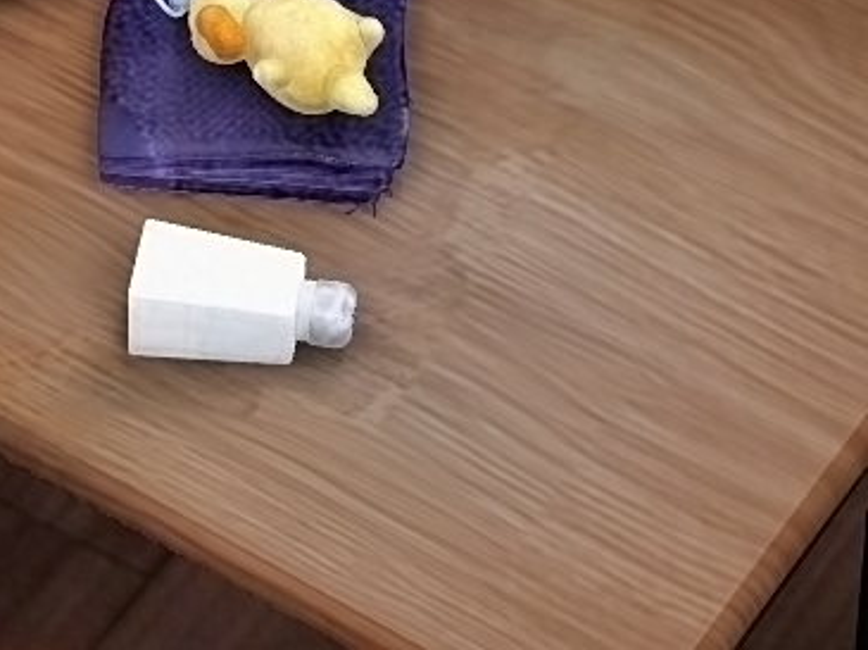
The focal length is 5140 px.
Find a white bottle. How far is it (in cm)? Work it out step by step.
Position in the image: (212, 282)
Opposite edges: (131, 284), (351, 333)
Size in the image = √((351 - 131)² + (333 - 284)²) = 225 px
Physical size ≈ 7.6 cm
Depth = focal length × physical size / size in the image = 5140 × 7.6 / 225 = 173.6 cm
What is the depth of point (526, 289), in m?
1.742
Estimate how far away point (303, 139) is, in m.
1.781
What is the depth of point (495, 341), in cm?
172.7
